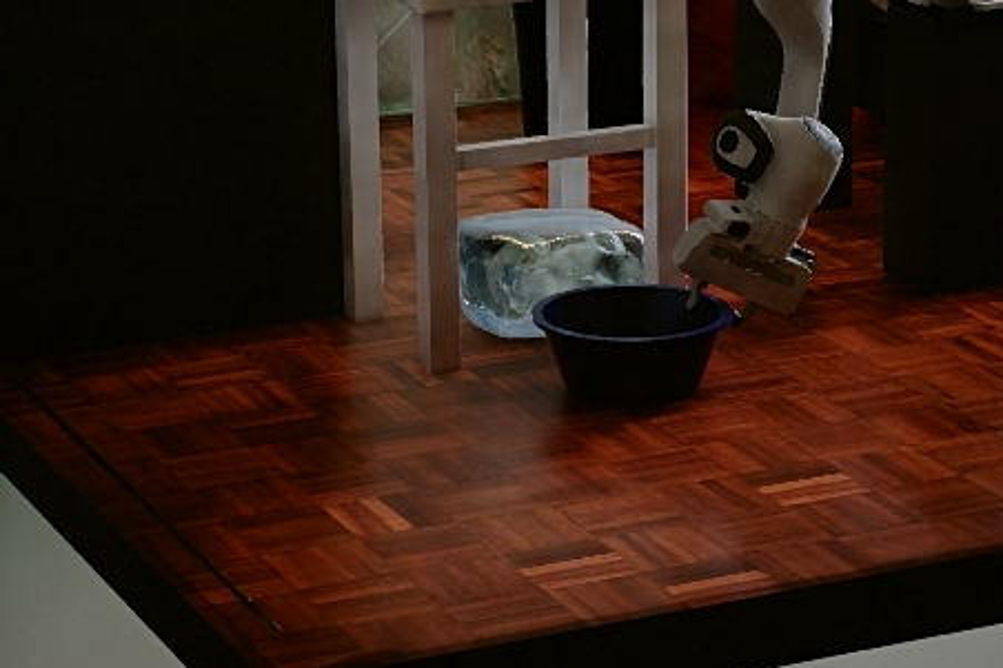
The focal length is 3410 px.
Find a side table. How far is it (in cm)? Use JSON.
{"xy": [655, 134], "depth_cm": 470.4}
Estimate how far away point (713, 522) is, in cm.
409.4
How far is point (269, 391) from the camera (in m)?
4.598
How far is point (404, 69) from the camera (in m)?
6.080
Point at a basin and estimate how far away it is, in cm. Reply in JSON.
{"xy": [635, 369], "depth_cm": 447.6}
